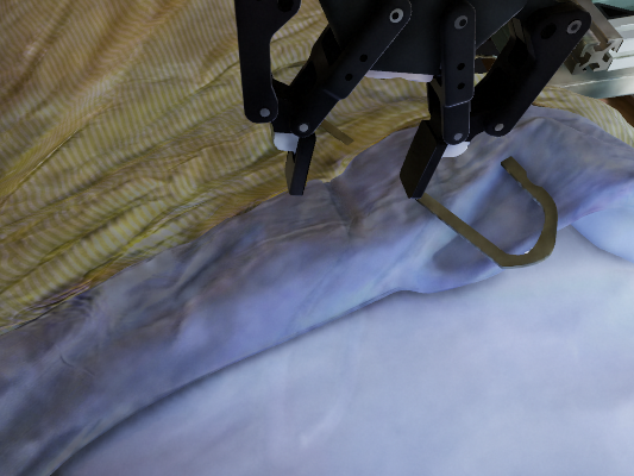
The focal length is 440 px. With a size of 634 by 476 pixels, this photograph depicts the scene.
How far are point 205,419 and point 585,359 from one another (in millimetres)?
305

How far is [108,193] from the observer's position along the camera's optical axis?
16.88 inches

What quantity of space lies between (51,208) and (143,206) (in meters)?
0.10

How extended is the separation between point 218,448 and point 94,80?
1.726 ft

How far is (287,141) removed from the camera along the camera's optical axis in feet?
0.67

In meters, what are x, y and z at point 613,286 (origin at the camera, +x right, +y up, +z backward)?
(0.246, -0.040, -0.387)

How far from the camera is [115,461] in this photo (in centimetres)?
35.8

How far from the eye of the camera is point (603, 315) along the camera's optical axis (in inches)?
14.76

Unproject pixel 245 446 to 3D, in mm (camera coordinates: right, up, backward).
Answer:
(-57, -164, -348)

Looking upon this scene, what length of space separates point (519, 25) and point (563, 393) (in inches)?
10.83

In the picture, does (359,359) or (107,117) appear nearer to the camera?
(359,359)

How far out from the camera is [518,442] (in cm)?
32.7

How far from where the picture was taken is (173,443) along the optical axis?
35.9cm

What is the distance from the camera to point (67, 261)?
393mm

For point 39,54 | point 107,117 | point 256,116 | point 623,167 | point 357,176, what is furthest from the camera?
point 39,54

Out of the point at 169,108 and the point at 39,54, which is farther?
the point at 39,54

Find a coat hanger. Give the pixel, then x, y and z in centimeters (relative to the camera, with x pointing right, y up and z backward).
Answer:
(514, 169), at (15.1, 5.3, -35.2)

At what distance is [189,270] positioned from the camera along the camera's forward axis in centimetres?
37.6
